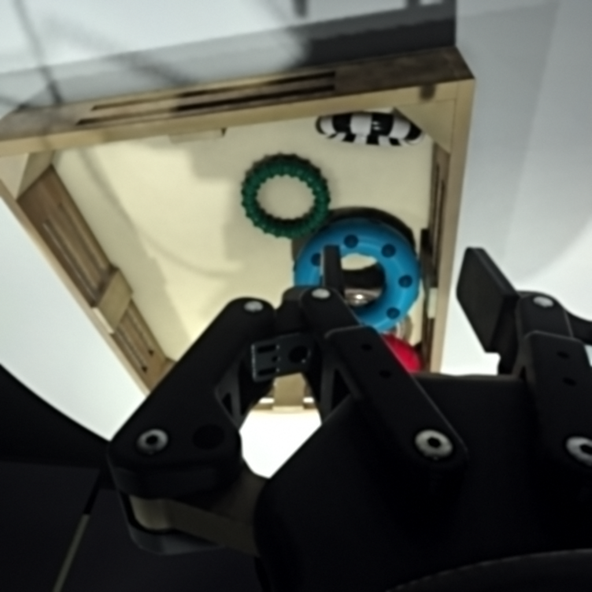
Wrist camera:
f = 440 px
In the gripper's frame of reference, is point 406,155 up or down from the jaws' axis, and how much, in meters? Return JSON. Positive means up.
Answer: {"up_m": 0.009}
Please state the horizontal and vertical adjustment that aligns the gripper's axis with point 355,79. (in meters) Return JSON. Use signs: + is right and up.
Answer: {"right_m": -0.012, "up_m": 0.056}
Is the dark green ring at 252,184 beyond where the jaws end up after a 0.2 m advance along their pointing direction? Return JSON.
Answer: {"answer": false}
Is the dark green ring at 252,184 leftward or rightward of the gripper? Return JSON.
Answer: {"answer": "left"}
By how much should the gripper move forward to bring its tips level with point 355,79, in meters? Return JSON.
Answer: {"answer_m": 0.100}
gripper-frame offset to point 304,65, in meters? Return JSON. Positive means right and up and forward.
Answer: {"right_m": -0.039, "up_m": 0.061, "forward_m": 0.133}
How far forward of the tool tip is point 406,155, along the tool axis, in meters? Return JSON.
Answer: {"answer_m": 0.138}
